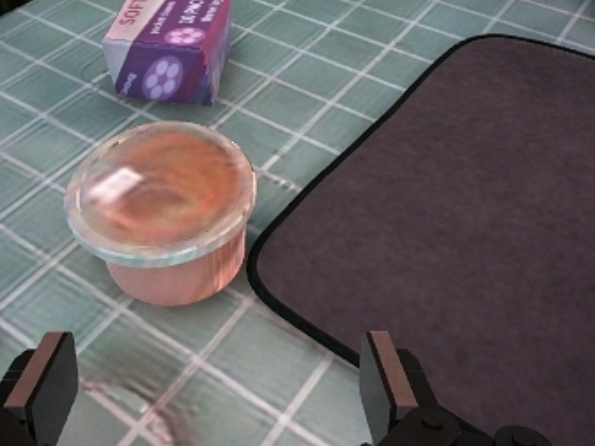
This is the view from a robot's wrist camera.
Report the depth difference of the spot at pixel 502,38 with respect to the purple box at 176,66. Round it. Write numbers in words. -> Eight centimetres
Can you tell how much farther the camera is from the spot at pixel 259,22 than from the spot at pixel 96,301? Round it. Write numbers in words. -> Seventeen centimetres
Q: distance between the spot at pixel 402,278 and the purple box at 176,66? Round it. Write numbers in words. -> Nineteen centimetres
